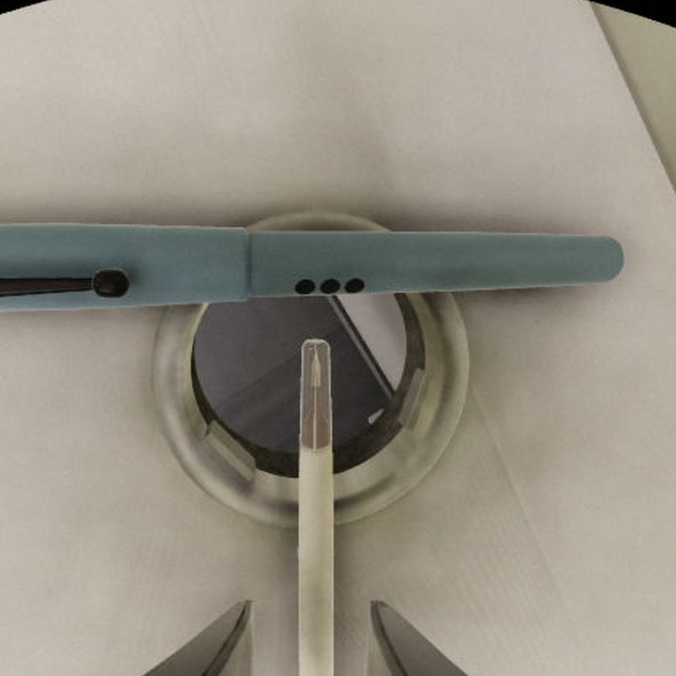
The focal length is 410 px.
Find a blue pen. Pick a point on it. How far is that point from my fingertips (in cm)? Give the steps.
Where the fingertips would meet: at (308, 638), depth ≈ 7.8 cm
Blue pen: at (305, 260), depth ≈ 7.2 cm
Forward = object depth - fingertip depth = 7.2 - 7.8 = -0.6 cm
Right of the fingertips ≈ 0.0 cm
Down from the fingertips ≈ -7.1 cm
Total distance = √(forward² + right² + down²) = √((-0.6)² + 0.0² + (-7.1)²) = 7.1 cm
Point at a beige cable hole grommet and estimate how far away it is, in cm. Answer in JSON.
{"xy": [204, 465], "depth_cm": 8.6}
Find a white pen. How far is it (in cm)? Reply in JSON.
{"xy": [315, 649], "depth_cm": 8.4}
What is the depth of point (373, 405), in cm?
88.5
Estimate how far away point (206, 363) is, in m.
0.83
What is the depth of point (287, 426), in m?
0.86
